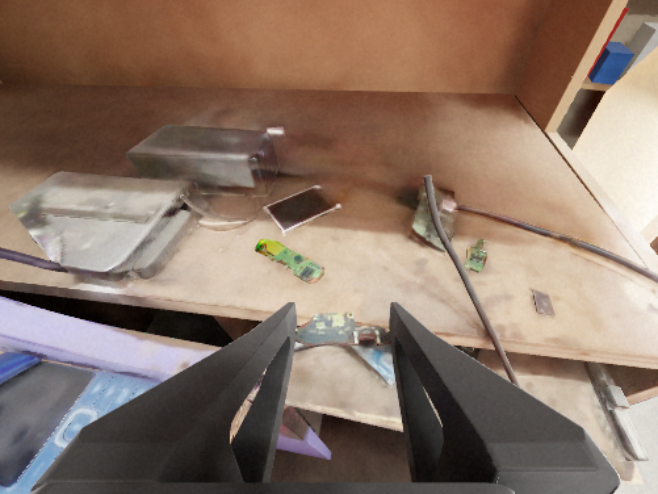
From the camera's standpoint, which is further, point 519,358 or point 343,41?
point 343,41

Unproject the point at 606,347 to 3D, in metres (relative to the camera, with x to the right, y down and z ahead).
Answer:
(0.167, 0.060, 0.146)

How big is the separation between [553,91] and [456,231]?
26.4 centimetres

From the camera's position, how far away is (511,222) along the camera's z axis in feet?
0.696

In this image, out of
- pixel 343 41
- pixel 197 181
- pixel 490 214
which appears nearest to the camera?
pixel 490 214

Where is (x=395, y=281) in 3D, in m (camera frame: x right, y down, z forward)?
(0.051, 0.025, 0.191)

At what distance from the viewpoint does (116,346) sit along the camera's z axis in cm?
14.8

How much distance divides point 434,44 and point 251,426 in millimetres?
509

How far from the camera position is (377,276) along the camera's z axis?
196 mm

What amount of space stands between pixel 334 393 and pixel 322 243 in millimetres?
124

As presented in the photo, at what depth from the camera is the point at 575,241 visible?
0.187m

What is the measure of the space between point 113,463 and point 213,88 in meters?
0.593

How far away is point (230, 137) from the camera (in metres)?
0.271

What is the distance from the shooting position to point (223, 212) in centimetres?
26.1

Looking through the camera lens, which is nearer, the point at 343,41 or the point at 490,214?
the point at 490,214

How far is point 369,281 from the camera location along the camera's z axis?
19.3cm

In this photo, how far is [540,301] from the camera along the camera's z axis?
16.7 centimetres
